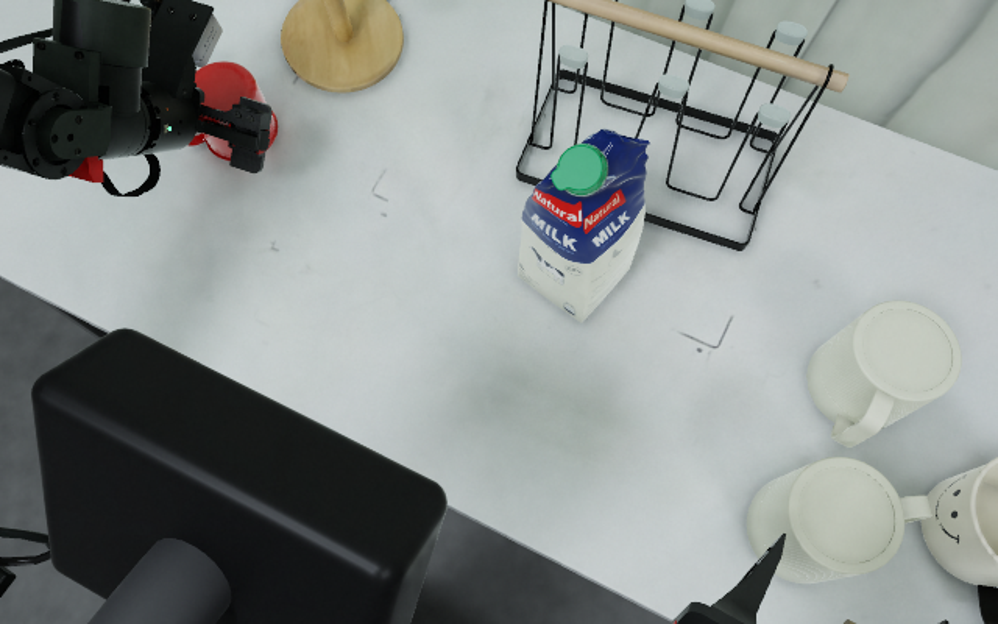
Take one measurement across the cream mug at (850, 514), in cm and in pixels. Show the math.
True size: about 13.3 cm
Edge pixels: (748, 540), (924, 496)
Apparent size = sqrt((924 - 748)^2 + (540 - 496)^2) = 181 px
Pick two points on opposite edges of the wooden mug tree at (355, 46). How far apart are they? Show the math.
True size: about 12.6 cm
Edge pixels: (282, 46), (403, 46)
Apparent size = 403 - 282 = 121 px
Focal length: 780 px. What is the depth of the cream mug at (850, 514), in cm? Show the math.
Depth = focal length * true size / apparent size = 780 * 13.3 / 181 = 57.3 cm
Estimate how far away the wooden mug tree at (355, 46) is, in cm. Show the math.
Depth = focal length * true size / apparent size = 780 * 12.6 / 121 = 81.2 cm
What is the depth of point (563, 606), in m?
1.309
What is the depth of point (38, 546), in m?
1.354
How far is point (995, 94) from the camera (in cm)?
69.1
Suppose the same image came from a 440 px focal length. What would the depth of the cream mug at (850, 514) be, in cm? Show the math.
Depth = focal length * true size / apparent size = 440 * 13.3 / 181 = 32.3 cm
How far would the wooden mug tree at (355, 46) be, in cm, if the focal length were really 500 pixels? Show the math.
Depth = focal length * true size / apparent size = 500 * 12.6 / 121 = 52.1 cm
